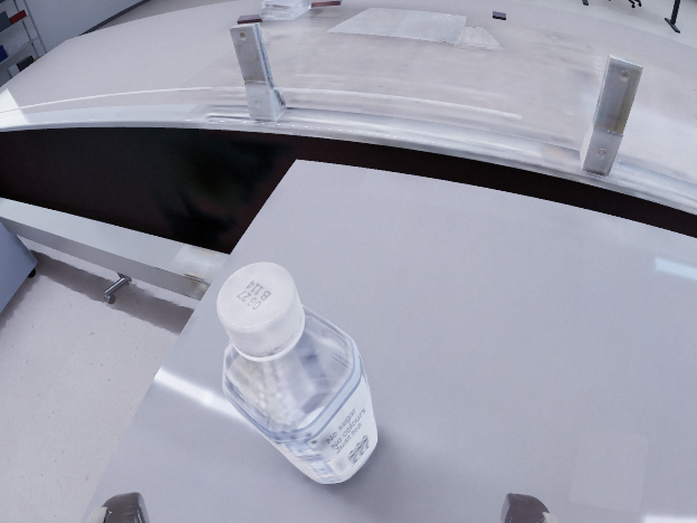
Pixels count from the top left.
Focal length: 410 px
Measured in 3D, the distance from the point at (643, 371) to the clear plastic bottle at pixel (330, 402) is 295mm.
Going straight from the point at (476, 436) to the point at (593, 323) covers 155mm.
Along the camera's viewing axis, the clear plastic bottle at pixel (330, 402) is 166mm out.
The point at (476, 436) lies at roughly 278mm from the camera.
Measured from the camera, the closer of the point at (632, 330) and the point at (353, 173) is the point at (632, 330).
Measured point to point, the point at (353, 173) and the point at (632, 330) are 356mm apart.
